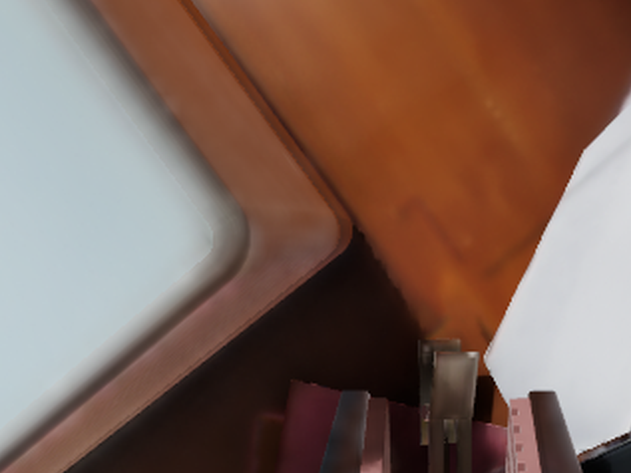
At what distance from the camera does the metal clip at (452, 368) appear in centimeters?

15.5

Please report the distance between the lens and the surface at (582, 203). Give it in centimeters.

16.1

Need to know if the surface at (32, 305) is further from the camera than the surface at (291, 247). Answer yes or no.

No

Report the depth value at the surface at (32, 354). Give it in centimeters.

8.6

